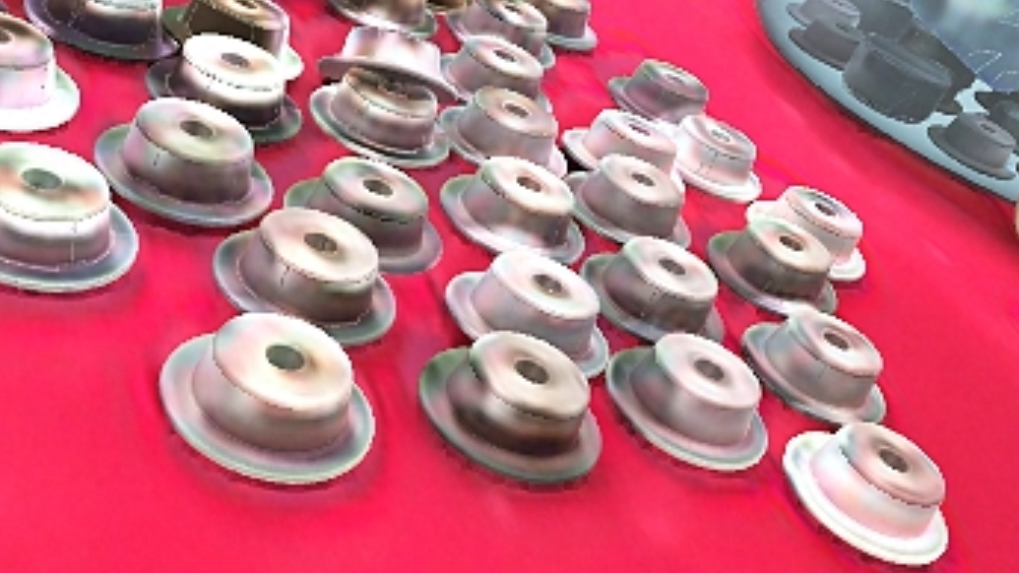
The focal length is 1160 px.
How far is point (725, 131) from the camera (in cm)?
31.4
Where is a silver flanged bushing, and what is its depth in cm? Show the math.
Location: (521, 388)
Endpoints: (428, 361), (602, 448)
Apparent size = √((602 - 428)² + (448 - 361)²) = 195 px
Real size ≈ 3.3 cm
Depth = focal length × real size / apparent size = 1160 × 3.3 / 195 = 19.6 cm
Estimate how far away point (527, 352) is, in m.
0.197
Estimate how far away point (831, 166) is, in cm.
35.7
